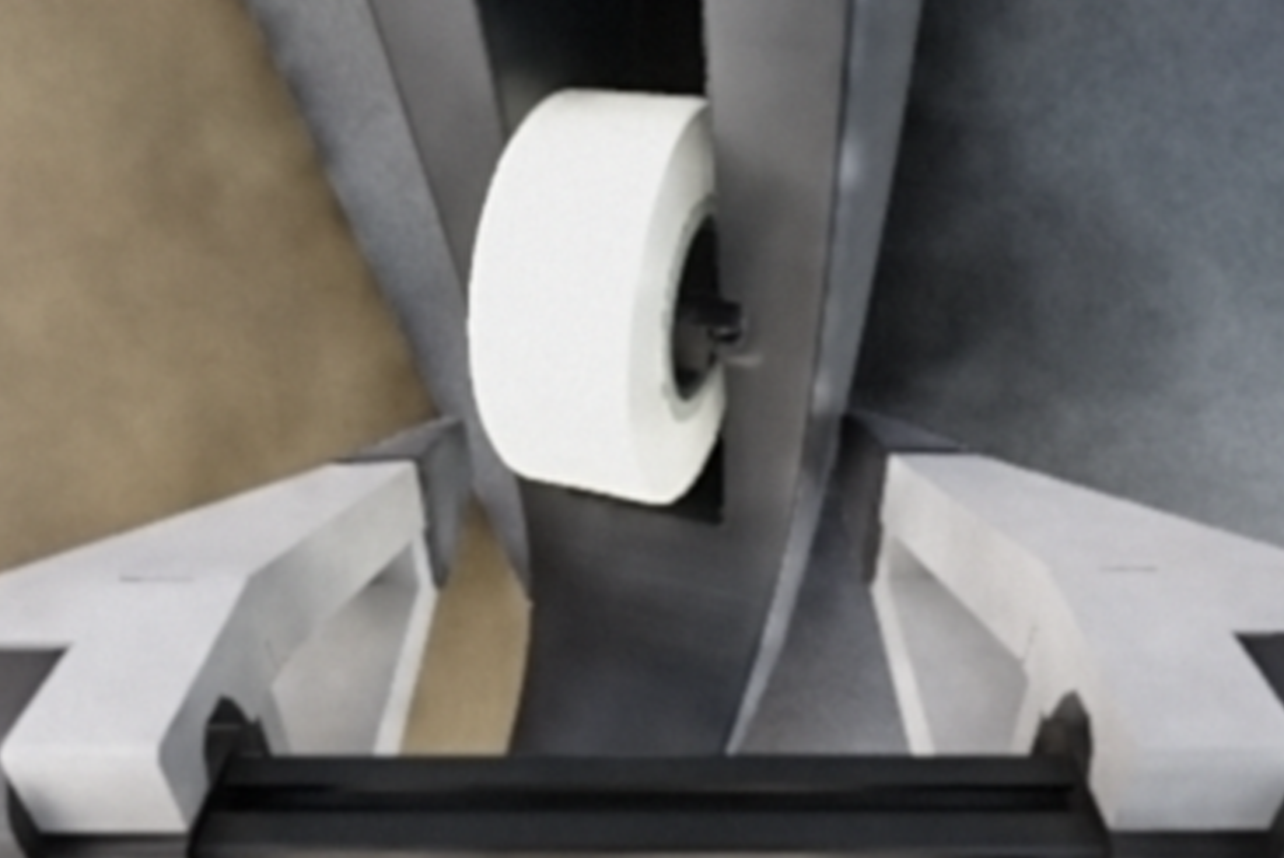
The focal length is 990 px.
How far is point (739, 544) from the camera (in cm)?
15.0
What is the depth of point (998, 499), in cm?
11.1
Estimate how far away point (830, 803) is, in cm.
8.6
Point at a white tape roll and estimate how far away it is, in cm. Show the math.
Position in the image: (558, 288)
Endpoints: (595, 486), (621, 95)
Span in the image = √((621 - 595)² + (486 - 95)²) = 392 px
Physical span ≈ 4.5 cm
Distance = focal length × physical span / span in the image = 990 × 4.5 / 392 = 11.4 cm
